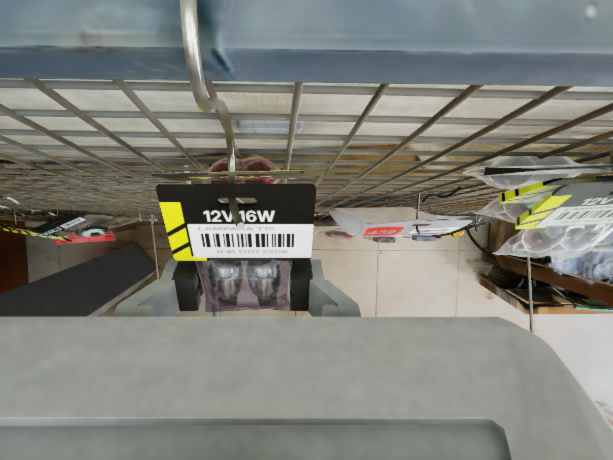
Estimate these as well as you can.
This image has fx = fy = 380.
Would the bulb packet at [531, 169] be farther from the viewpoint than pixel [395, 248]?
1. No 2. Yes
1.
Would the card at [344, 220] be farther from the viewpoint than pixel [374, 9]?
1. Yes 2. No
1.
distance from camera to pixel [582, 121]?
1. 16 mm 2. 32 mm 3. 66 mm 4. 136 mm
4.
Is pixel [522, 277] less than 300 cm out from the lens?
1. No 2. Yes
2.
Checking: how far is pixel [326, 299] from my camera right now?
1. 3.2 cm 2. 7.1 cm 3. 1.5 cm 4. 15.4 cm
4.
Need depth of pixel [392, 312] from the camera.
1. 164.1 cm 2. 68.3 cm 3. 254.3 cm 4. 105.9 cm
1.
